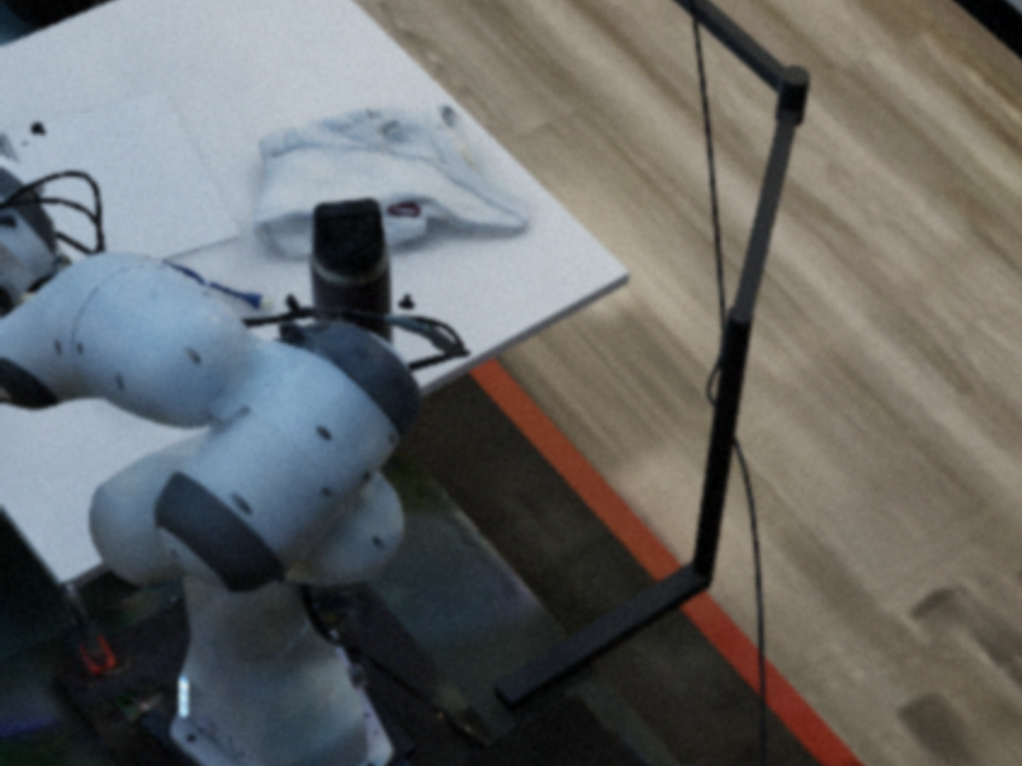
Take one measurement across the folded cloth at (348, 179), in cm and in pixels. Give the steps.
Actual size ~ 28.1 cm
Edges: (263, 189), (492, 163)
Size in pixels = sqrt((492 - 263)**2 + (189 - 163)**2) = 230 px
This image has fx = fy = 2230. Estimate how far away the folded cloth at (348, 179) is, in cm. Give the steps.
Distance from the camera = focal length * actual size / size in pixels = 2230 * 28.1 / 230 = 272.4 cm
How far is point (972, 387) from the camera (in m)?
3.575
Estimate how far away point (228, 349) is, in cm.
158.5
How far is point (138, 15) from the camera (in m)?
2.880
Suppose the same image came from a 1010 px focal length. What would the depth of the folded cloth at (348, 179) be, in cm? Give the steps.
Distance from the camera = focal length * actual size / size in pixels = 1010 * 28.1 / 230 = 123.4 cm
